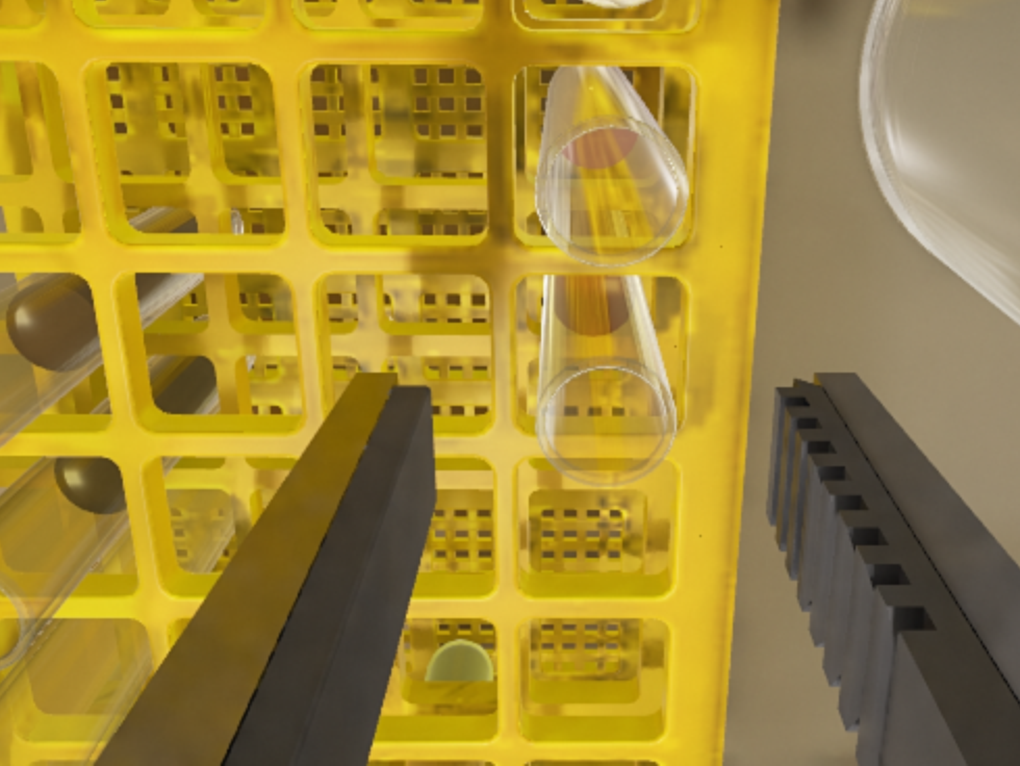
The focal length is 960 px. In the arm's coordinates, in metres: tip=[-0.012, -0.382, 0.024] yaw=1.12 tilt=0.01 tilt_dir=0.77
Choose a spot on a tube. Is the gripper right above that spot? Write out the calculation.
Tube: at (619, 390)
Going straight down, the gripper lands at: (592, 307)
Gap right in the image: about 0.002 m
Gap up in the image: about -0.004 m
Image right, in the arm's axes = (cos(yaw), sin(yaw)) = (cos(1.12), sin(1.12)) = (0.436, 0.900)
Image up, in the arm's axes = (-sin(yaw), cos(yaw)) = (-0.900, 0.436)
Move = gap right * image right + gap up * image up = 0.002 * (0.436, 0.900) + (-0.004) * (-0.900, 0.436) = (0.004, 0.000) m
New position = tip + move = (-0.012, -0.382) + (0.004, 0.000) = (-0.008, -0.382) m
Distance to move = sqrt(0.004^2 + 0.000^2) = 0.004 m
Lined up (within 0.02 m)? 0.004 < 0.02, so yes
